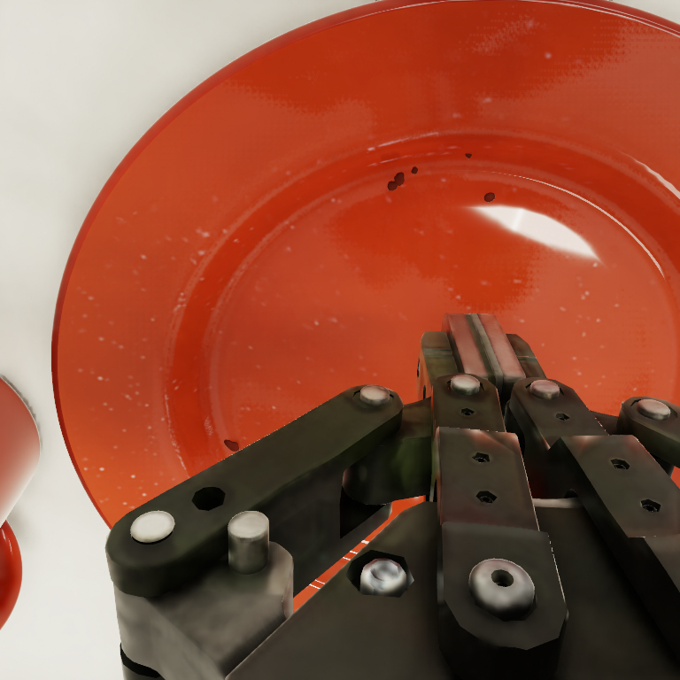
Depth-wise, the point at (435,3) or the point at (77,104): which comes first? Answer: The point at (435,3)
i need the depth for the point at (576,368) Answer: Roughly 219 mm
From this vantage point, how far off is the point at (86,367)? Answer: Roughly 204 mm
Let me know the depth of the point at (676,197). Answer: Roughly 176 mm
